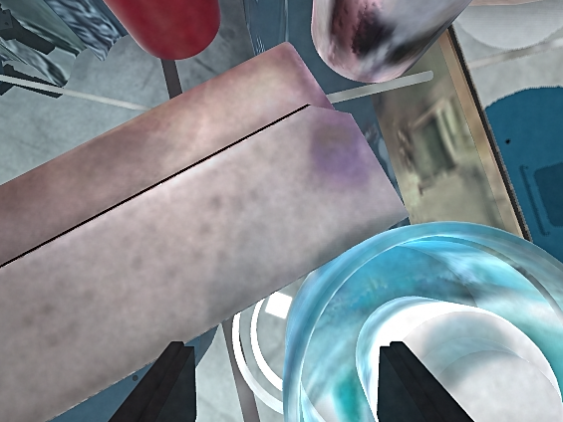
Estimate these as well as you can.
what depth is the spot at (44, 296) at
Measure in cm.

About 9.1 centimetres

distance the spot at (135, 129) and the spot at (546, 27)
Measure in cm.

About 15.7 centimetres

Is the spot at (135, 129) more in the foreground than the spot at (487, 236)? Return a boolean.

False

